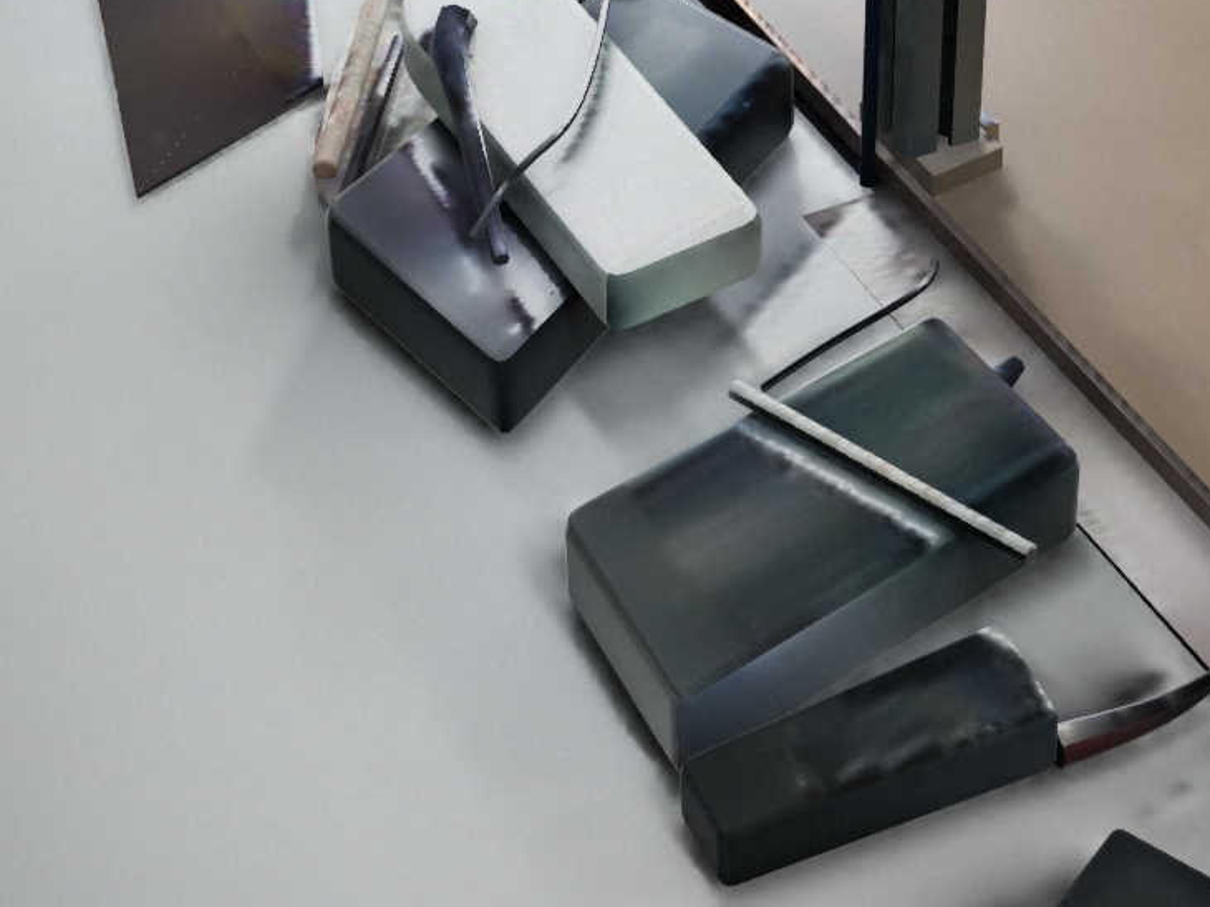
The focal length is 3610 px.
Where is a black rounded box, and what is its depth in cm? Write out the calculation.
Location: (771, 793)
Edge pixels: (694, 836), (1041, 688)
Size in the image = sqrt((1041 - 694)^2 + (836 - 688)^2) = 377 px
Physical size: about 15.0 cm
Depth = focal length * physical size / size in the image = 3610 * 15.0 / 377 = 143.6 cm
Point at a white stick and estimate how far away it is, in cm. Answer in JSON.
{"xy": [937, 503], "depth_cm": 146.3}
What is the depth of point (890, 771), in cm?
137.7
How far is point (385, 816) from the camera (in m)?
1.40
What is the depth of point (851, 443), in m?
1.49
